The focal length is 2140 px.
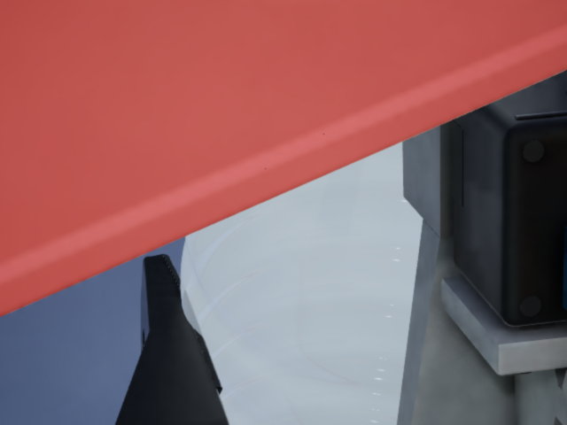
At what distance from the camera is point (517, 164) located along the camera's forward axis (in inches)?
11.10

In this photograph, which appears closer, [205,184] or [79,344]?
[205,184]

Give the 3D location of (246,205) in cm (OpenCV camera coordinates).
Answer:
(-0.4, -0.1, 21.3)

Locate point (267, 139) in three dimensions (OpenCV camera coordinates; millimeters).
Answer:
(-2, -7, 214)

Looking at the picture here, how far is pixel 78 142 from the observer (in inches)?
7.84

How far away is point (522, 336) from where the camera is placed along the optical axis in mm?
290

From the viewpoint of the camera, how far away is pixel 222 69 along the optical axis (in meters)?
0.207

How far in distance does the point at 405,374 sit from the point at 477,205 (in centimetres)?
3.6

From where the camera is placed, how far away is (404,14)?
8.62 inches

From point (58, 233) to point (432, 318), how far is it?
12.0cm

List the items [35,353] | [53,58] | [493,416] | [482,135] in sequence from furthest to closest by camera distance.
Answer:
[35,353], [493,416], [482,135], [53,58]

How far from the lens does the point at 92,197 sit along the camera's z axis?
20.3 cm

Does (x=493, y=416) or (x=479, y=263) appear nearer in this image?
(x=479, y=263)

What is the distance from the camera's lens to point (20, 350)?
2.258 ft

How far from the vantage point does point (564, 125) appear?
0.282 m

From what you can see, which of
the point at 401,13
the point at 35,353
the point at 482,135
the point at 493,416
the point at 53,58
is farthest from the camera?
the point at 35,353

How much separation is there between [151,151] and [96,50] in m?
0.013

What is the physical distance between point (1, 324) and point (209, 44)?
1.649 feet

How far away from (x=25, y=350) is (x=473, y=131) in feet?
1.354

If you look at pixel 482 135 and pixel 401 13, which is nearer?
pixel 401 13

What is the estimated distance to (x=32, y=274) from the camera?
0.200m

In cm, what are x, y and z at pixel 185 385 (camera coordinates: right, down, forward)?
(-1.6, 2.9, 36.0)
